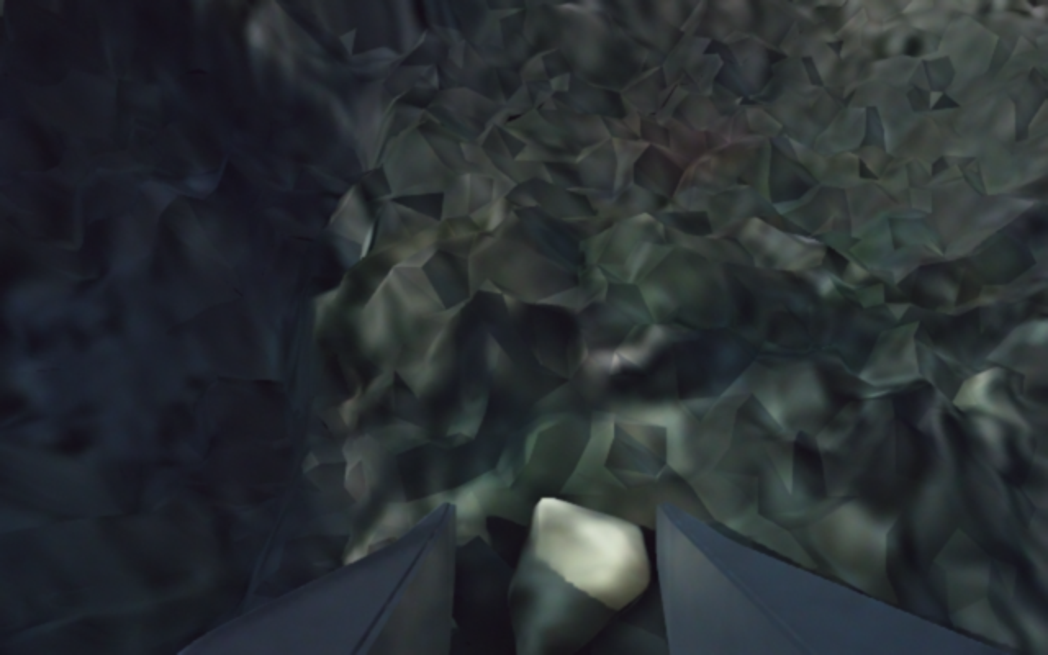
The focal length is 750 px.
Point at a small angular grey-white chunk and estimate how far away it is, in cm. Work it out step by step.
Location: (608, 567)
Opposite edges: (514, 569), (633, 605)
Size in the image = √((633 - 514)² + (605 - 569)²) = 124 px
Actual size ≈ 2.4 cm
Distance from the camera = focal length × actual size / size in the image = 750 × 2.4 / 124 = 14.5 cm
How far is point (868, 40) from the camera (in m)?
0.306
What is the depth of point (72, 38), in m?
0.247
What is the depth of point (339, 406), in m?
0.178
